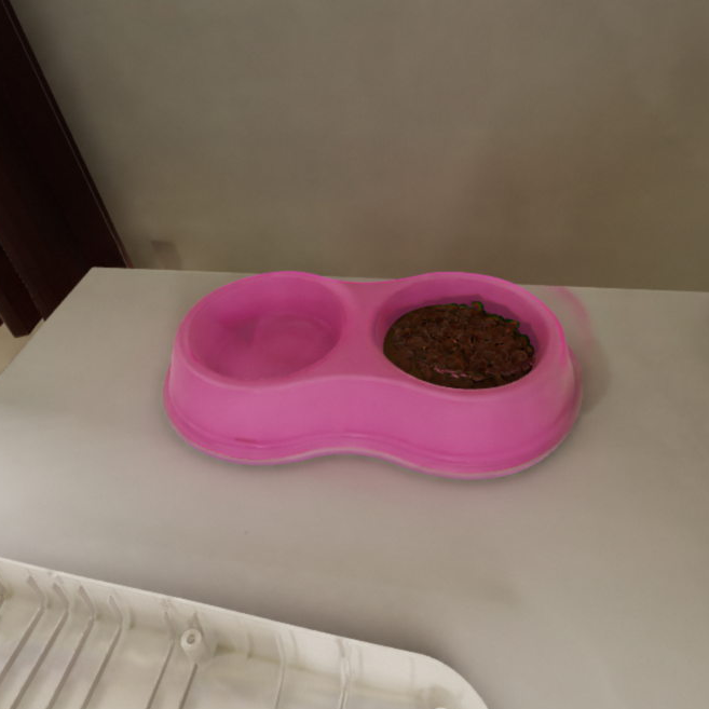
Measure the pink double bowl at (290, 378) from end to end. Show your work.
Physical size ≈ 20.5 cm
Edge pixels: (171, 355), (582, 384)
Size in the image = √((582 - 171)² + (384 - 355)²) = 412 px
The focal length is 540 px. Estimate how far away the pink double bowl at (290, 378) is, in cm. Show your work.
Distance = focal length · physical size / size in the image = 540 · 20.5 / 412 = 26.9 cm
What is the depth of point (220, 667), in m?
0.196
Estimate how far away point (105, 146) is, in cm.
71.6
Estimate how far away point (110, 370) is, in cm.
32.4
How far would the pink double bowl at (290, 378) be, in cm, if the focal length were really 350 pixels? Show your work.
Distance = focal length · physical size / size in the image = 350 · 20.5 / 412 = 17.4 cm
